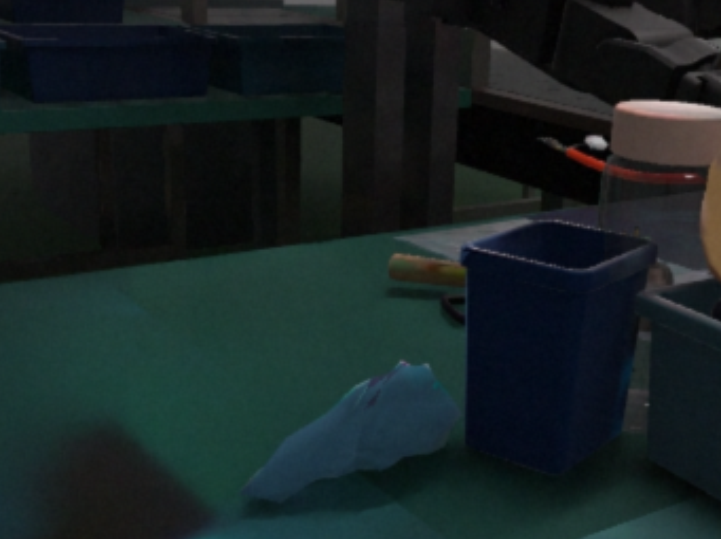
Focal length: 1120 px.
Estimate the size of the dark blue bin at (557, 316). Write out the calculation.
Real size: about 13.9 cm
Opposite edges: (516, 464), (564, 221)
Apparent size = sqrt((564 - 516)^2 + (464 - 221)^2) = 248 px
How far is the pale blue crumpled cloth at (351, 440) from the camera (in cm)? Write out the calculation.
Real size: about 10.8 cm
Opposite edges: (249, 494), (445, 392)
Apparent size = sqrt((445 - 249)^2 + (494 - 392)^2) = 221 px
Depth = focal length * real size / apparent size = 1120 * 10.8 / 221 = 54.7 cm
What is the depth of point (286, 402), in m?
0.645
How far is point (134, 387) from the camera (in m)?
0.654
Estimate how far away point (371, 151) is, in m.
1.482
